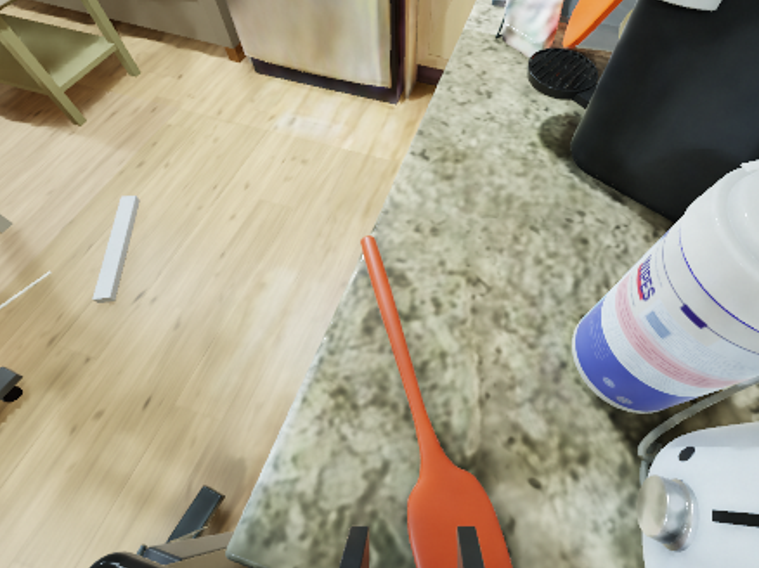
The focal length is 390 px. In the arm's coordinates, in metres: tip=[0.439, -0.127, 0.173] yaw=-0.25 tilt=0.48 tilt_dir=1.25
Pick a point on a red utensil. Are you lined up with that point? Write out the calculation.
Red utensil: pixel (453, 489)
Where the gripper would land: (408, 526)
Gap right in the picture ≈ 0.035 m
Gap up in the picture ≈ 0.025 m
Picture right, in the arm's axes = (cos(yaw), sin(yaw)) = (cos(-0.25), sin(-0.25)) = (0.969, -0.247)
Picture up, in the arm's axes = (-sin(yaw), cos(yaw)) = (0.247, 0.969)
Move = gap right × picture right + gap up × picture up = 0.035 × (0.969, -0.247) + 0.025 × (0.247, 0.969) = (0.040, 0.016) m
New position = tip + move = (0.439, -0.127) + (0.040, 0.016) = (0.479, -0.111) m
Length of the move = √(0.040² + 0.016²) = 0.043 m
Lined up (within 0.02 m)? 0.043 ≥ 0.02, so no
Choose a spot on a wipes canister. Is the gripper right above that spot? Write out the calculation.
Wipes canister: pixel (744, 295)
Where the gripper would land: (408, 526)
Gap right in the picture ≈ 0.165 m
Gap up in the picture ≈ 0.106 m
Picture right, in the arm's axes = (cos(yaw), sin(yaw)) = (cos(-0.25), sin(-0.25)) = (0.969, -0.247)
Picture up, in the arm's axes = (-sin(yaw), cos(yaw)) = (0.247, 0.969)
Move = gap right × picture right + gap up × picture up = 0.165 × (0.969, -0.247) + 0.106 × (0.247, 0.969) = (0.186, 0.062) m
New position = tip + move = (0.439, -0.127) + (0.186, 0.062) = (0.625, -0.065) m
Length of the move = √(0.186² + 0.062²) = 0.196 m
Lined up (within 0.02 m)? 0.196 ≥ 0.02, so no
